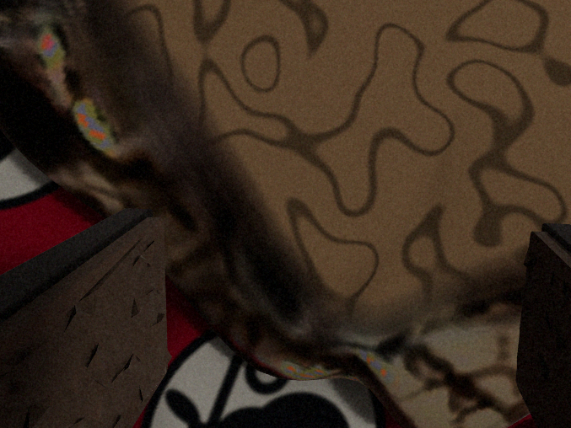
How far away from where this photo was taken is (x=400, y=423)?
0.230 metres

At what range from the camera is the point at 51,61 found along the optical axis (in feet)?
0.755

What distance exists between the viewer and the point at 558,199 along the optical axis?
8.46 inches

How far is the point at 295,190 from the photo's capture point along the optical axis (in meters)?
0.232

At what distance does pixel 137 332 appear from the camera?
0.075 m

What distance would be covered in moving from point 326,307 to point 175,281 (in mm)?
65

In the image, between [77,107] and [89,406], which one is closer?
[89,406]

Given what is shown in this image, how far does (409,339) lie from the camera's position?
22.0 cm

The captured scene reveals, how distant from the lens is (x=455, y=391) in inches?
8.56

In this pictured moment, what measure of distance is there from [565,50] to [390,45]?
78mm

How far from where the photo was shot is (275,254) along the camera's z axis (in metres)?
0.233

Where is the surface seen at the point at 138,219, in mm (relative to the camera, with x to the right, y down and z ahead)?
(-20, 1, 79)

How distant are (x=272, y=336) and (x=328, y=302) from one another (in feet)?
0.091

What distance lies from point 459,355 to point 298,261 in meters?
0.074

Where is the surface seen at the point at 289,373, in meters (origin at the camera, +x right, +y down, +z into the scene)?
(0.003, 0.067, 0.241)

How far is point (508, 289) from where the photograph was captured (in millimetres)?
214

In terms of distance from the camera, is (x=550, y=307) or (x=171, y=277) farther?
(x=171, y=277)

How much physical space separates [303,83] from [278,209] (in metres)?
0.054

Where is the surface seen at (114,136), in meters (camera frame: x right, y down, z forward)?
(-0.068, -0.032, 0.229)

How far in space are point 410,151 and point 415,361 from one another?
0.280 ft

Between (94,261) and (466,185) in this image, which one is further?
(466,185)
